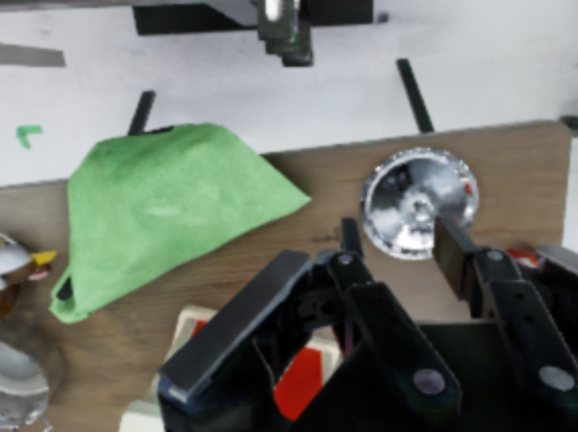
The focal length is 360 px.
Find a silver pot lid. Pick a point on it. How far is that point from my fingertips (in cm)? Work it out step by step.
Where the fingertips would meet: at (393, 235), depth ~ 17.2 cm
Silver pot lid: at (441, 187), depth ~ 29.2 cm
Ahead = object depth - fingertip depth = 29.2 - 17.2 = 12.0 cm
Right of the fingertips ~ 6.1 cm
Down from the fingertips ~ -2.2 cm
Distance = sqrt(ahead**2 + right**2 + down**2) = sqrt(12.0**2 + 6.1**2 + (-2.2)**2) = 13.6 cm
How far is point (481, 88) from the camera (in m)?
0.96
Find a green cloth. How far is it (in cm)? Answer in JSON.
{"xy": [147, 203], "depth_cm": 27.2}
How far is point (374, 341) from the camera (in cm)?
8.3
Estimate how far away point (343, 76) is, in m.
0.94
